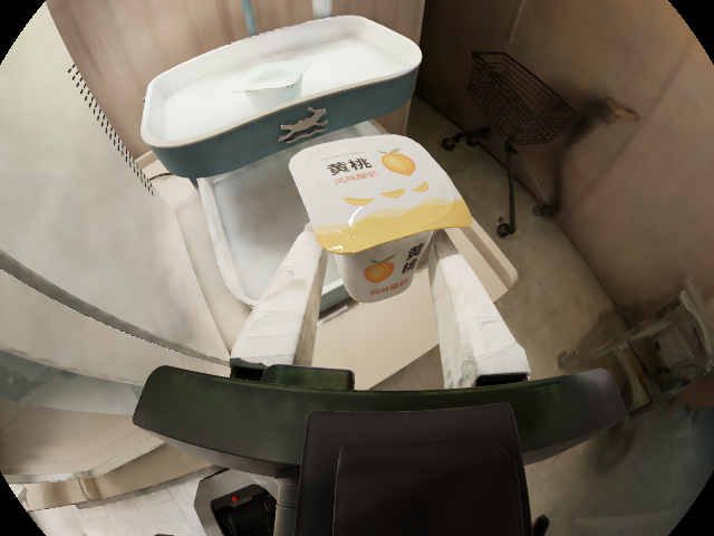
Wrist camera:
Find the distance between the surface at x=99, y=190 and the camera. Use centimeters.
It's roughly 18.4 centimeters from the lens.
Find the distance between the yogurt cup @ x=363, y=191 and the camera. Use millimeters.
It's 102 millimeters away.
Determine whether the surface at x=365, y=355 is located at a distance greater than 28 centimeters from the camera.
Yep.
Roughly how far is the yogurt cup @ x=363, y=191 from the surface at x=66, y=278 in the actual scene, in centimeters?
Estimated: 17.7 centimeters.
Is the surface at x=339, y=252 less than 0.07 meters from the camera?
Nope.
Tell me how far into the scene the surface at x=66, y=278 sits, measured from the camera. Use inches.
4.1 inches or so.
